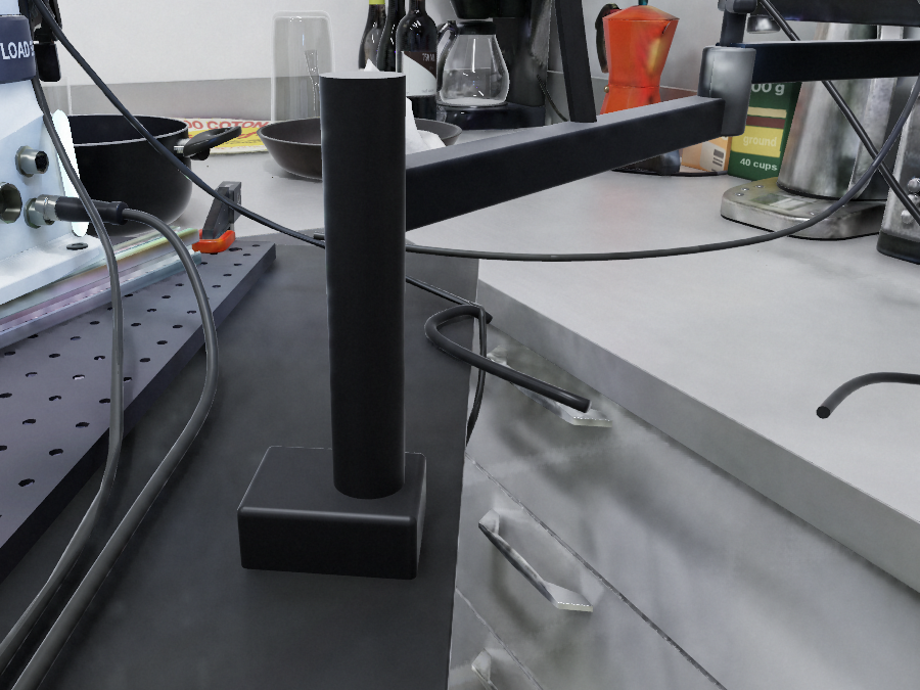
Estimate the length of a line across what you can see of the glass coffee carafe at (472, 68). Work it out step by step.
Real size ~ 15.9 cm
Endpoints: (472, 20), (472, 105)
Apparent size = 105 - 20 = 85 px
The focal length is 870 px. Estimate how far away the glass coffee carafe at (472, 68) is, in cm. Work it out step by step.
Depth = focal length * real size / apparent size = 870 * 15.9 / 85 = 162.7 cm
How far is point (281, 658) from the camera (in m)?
0.276
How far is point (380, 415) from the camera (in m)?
0.303
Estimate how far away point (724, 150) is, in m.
1.294
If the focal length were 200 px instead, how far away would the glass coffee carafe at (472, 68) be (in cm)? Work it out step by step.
Depth = focal length * real size / apparent size = 200 * 15.9 / 85 = 37.4 cm
